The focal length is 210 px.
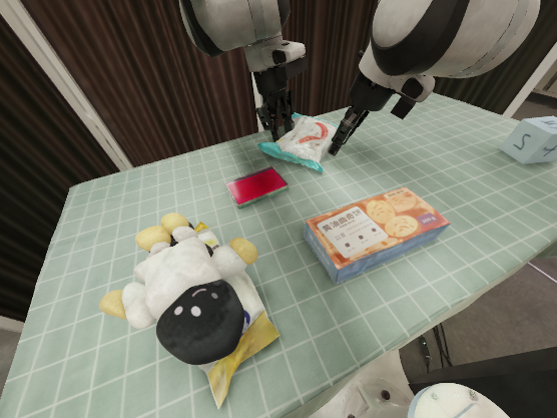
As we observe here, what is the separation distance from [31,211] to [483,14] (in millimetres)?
989

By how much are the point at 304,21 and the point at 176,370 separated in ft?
3.087

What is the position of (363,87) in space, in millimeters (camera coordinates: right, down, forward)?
(150, -216, 378)

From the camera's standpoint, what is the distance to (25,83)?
20.94 inches

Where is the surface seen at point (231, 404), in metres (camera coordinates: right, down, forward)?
(-0.052, 0.217, 0.223)

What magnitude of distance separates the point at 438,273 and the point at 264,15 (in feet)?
1.597

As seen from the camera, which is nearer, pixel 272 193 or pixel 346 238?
pixel 346 238

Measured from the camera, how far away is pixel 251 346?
24.8 centimetres

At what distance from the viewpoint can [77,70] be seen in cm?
59.9

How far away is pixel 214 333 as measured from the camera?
194 mm

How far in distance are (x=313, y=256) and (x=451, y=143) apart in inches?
19.72

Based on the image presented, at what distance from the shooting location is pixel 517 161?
1.583 feet

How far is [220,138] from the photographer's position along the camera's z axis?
2.683ft

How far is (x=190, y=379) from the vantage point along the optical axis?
9.44 inches

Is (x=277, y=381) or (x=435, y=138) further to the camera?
(x=435, y=138)

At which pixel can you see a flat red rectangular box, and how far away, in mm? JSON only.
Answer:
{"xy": [263, 188], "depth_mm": 445}

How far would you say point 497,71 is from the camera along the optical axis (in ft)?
2.731

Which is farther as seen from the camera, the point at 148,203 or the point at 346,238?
the point at 148,203
